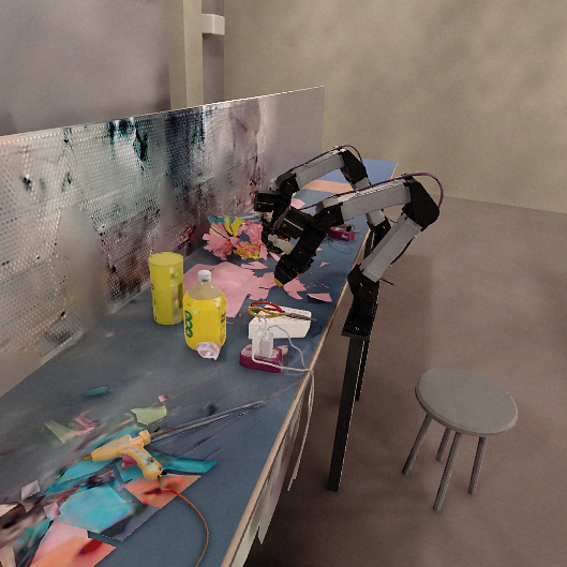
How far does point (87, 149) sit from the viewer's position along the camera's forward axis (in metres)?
1.10

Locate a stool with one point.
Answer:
(460, 392)

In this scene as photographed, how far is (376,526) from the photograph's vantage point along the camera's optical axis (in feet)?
5.02

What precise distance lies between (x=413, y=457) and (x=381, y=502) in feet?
0.68

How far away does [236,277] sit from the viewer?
154.6 cm

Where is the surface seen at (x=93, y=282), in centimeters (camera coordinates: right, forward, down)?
(-50.2, 120.2, -0.2)

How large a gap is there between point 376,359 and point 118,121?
176.5 cm

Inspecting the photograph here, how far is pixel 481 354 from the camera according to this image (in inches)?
100.16

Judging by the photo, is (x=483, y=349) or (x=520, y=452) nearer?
(x=520, y=452)

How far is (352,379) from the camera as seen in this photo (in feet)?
4.66

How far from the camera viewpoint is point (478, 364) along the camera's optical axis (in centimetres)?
244.7

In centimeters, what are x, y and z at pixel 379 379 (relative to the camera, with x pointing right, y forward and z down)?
(49.3, 227.5, 49.3)

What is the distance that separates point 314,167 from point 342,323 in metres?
1.39

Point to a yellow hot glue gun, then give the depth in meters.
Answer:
(150, 466), 0.790 meters

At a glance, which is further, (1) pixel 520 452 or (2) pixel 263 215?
(1) pixel 520 452

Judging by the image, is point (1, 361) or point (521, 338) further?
point (521, 338)

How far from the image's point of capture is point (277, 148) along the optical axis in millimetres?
2556

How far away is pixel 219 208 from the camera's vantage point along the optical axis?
190.6 cm

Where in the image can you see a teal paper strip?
(189, 464)

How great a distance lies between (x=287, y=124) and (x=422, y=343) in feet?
4.95
